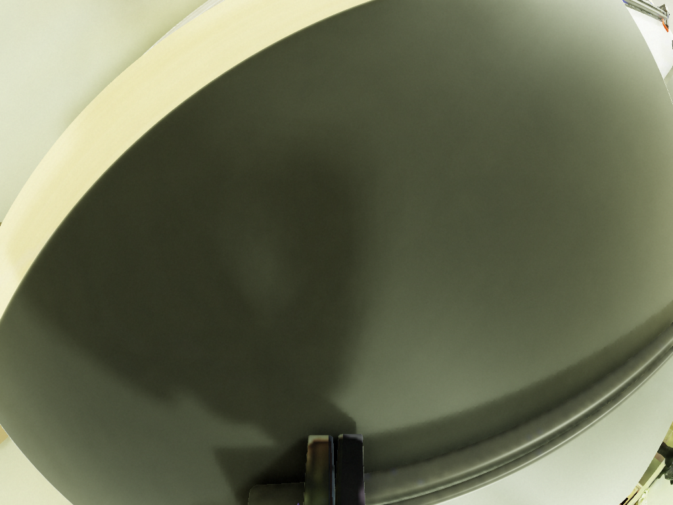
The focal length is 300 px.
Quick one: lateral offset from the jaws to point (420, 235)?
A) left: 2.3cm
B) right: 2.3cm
B
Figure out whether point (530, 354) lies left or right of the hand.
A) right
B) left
A
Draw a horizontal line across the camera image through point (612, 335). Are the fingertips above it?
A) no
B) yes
A
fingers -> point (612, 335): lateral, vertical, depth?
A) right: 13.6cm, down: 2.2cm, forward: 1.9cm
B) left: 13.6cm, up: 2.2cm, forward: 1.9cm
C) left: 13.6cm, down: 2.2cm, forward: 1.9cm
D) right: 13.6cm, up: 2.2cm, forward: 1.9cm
D
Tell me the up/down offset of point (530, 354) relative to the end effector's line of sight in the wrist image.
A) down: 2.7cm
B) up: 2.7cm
B
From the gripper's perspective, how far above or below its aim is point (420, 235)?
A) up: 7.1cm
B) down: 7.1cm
A
